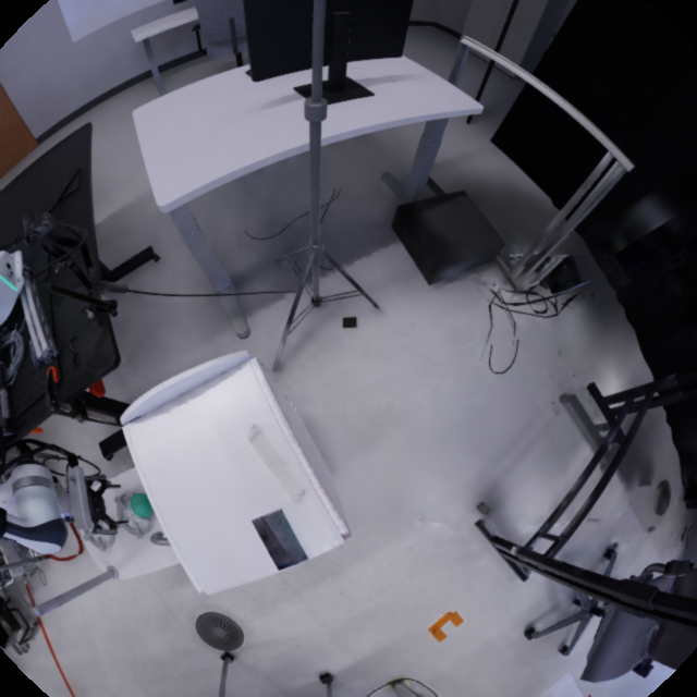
the light stand at pixel (316, 102) camera range ... 19.3 in
estimated depth of the spot at pixel (233, 415) ... 16.9 in
farthest of the spot at pixel (70, 291) and the spot at pixel (449, 219) ... The spot at pixel (449, 219)
the spot at pixel (229, 392) camera depth ... 17.2 in
camera range to the spot at pixel (45, 242) ... 13.0 in
the light stand at pixel (316, 102) distance from the spot at pixel (45, 242) ... 22.0 in
estimated 3D distance, the spot at pixel (229, 392) to the spot at pixel (70, 291) ... 13.0 in
